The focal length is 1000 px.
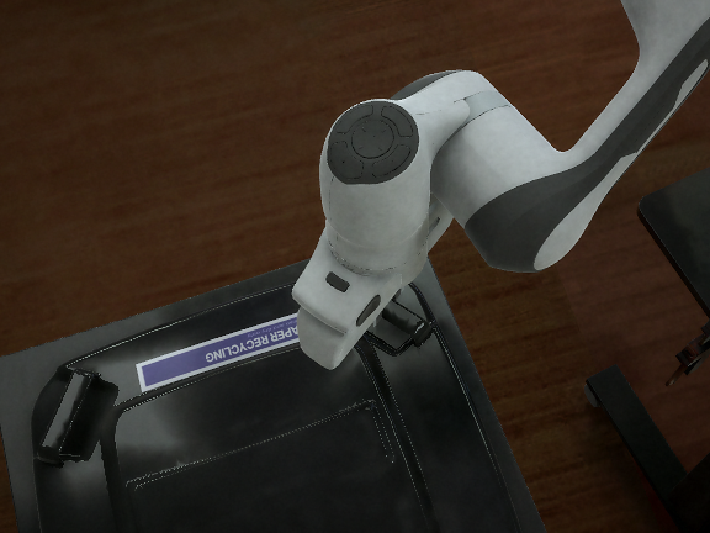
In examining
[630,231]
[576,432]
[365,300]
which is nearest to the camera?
[365,300]

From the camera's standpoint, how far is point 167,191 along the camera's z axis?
2313 mm

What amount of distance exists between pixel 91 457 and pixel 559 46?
1817 millimetres

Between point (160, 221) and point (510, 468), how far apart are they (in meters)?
1.46

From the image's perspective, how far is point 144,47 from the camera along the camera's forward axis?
2511 millimetres

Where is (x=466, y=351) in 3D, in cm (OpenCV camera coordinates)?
(11.5, 8.7, 103.0)

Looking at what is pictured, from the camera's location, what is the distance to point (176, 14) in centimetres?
255.6

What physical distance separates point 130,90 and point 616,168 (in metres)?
1.88

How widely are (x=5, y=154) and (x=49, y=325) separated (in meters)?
0.48

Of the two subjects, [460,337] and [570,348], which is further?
[570,348]

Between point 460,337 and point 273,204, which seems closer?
point 460,337

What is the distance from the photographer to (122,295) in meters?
2.20

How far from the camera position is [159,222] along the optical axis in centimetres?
227.6

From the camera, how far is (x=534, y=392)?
2.05 m

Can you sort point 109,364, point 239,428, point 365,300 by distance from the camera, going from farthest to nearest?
point 109,364 → point 239,428 → point 365,300

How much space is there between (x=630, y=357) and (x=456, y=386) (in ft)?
3.92

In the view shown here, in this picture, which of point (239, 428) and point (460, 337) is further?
point (460, 337)

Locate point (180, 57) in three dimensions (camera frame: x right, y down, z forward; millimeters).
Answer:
(-434, -520, 2491)

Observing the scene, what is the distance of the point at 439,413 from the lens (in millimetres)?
962

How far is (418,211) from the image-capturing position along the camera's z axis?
2.562ft

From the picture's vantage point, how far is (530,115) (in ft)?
7.74

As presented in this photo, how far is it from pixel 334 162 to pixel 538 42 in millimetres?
1837

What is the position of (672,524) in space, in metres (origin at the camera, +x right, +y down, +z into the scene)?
(0.607, 0.494, 1.913)
